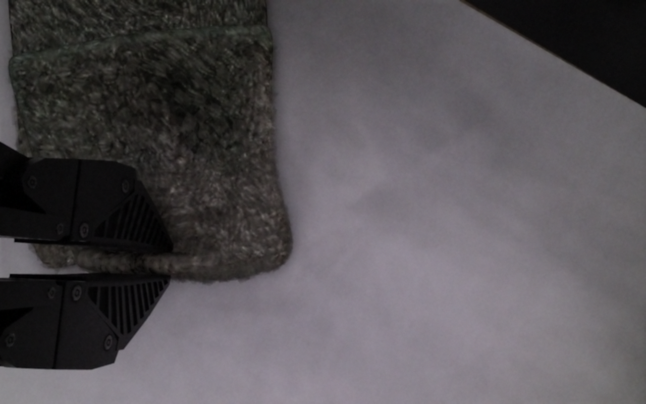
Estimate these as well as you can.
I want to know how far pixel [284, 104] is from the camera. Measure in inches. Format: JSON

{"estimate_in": 9.2}

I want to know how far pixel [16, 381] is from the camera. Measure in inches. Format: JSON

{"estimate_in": 9.4}

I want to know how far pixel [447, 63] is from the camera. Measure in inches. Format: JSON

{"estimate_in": 9.1}

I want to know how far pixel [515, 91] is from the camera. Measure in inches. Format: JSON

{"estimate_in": 9.1}

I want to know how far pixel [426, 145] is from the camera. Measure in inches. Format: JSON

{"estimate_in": 9.2}

